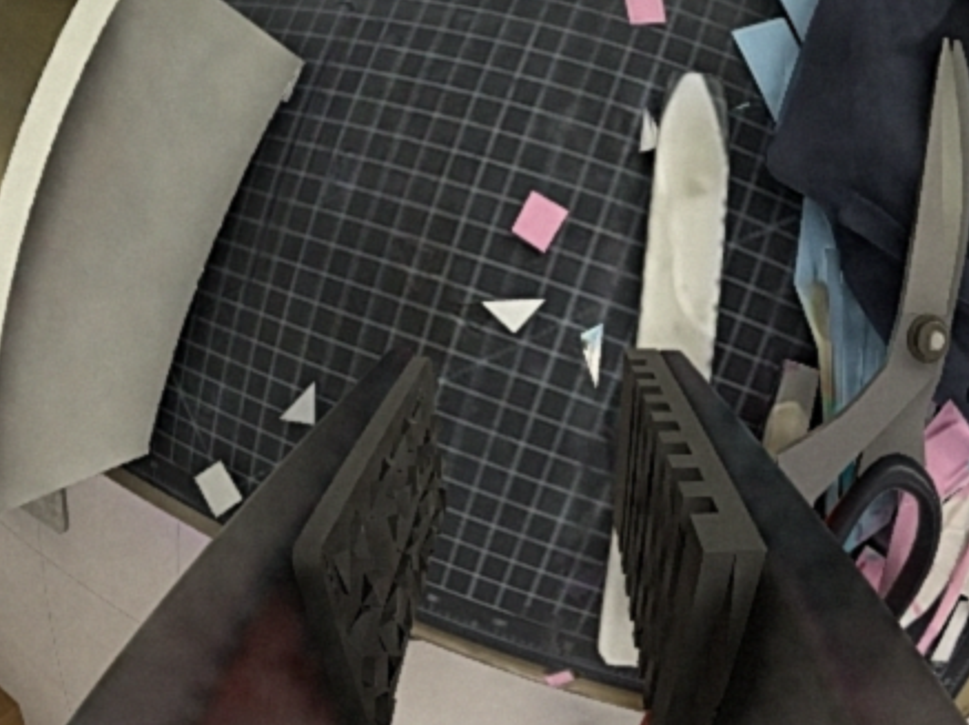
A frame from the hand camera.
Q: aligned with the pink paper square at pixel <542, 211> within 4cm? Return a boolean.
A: True
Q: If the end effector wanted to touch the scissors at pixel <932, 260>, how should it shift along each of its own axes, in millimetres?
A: The hand-frame displacement from the fingertips to the scissors at pixel <932, 260> is 101mm right, 18mm up and 61mm forward.
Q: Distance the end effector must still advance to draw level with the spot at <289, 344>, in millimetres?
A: 108mm along the approach axis.
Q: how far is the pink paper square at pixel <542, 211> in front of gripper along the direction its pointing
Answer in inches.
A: The pink paper square at pixel <542, 211> is 4.2in ahead.
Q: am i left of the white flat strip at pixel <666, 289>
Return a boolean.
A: True
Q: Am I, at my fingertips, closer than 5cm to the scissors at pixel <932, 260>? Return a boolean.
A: False
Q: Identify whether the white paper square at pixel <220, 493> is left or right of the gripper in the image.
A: My answer: left.
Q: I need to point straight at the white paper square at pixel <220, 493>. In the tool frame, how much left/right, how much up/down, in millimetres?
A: The in-plane displacement from the gripper axis to the white paper square at pixel <220, 493> amounts to 121mm left and 74mm down.
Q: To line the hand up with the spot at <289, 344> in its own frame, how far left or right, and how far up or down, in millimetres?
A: Aligning the claw with the spot at <289, 344> in the end effector's frame takes 86mm left and 21mm down.
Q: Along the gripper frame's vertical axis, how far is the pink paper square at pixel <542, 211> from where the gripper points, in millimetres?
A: The up/down move of the end effector in its own frame that lines it up with the pink paper square at pixel <542, 211> is 20mm up.
